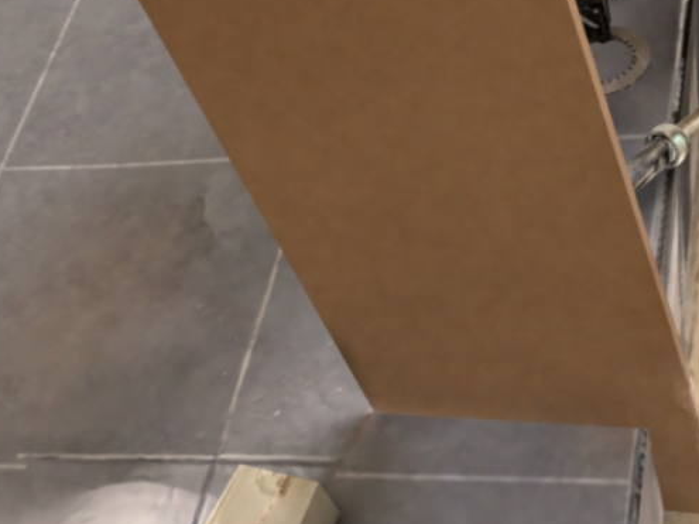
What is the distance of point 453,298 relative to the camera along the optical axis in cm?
107.2

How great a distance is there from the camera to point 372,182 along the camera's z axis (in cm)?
97.4

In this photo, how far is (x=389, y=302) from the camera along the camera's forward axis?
43.43 inches

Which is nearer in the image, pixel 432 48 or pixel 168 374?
pixel 432 48

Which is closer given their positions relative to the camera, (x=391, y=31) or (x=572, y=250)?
(x=391, y=31)

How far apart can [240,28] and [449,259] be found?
260 millimetres

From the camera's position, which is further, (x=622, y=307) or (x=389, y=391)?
(x=389, y=391)

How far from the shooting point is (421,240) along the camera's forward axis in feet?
3.338

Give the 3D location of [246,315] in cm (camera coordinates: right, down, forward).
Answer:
(-11.0, 5.8, 140.8)

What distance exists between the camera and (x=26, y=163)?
1.679 m

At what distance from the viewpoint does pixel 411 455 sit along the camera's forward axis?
122.9 centimetres

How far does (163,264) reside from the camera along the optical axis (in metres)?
1.497

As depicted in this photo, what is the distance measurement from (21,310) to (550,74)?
2.860 ft

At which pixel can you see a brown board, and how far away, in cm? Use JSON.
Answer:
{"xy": [386, 164], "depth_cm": 95.2}

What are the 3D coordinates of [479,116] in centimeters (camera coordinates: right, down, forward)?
(8.8, -9.8, 88.3)

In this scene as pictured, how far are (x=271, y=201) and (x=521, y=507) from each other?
0.368 meters

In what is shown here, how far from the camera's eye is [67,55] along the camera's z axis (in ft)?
5.874

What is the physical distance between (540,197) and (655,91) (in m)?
0.540
